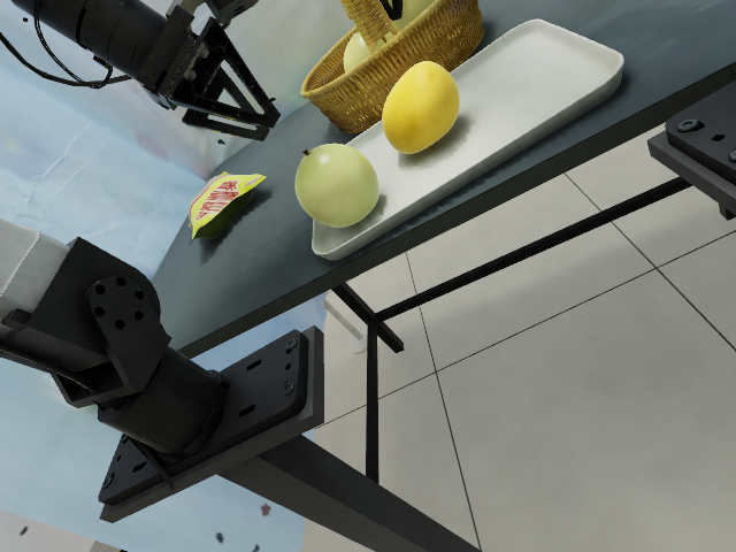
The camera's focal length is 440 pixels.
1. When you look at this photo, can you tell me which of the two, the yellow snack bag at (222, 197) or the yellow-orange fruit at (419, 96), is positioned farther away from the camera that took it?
the yellow snack bag
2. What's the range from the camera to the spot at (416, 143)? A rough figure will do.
approx. 16 inches
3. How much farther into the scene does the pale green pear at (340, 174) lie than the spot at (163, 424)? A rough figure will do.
approx. 4 inches
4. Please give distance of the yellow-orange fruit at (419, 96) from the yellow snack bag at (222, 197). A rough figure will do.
approx. 15 inches
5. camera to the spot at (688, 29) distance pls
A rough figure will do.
approx. 13 inches
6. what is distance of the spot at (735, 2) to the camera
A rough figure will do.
approx. 13 inches
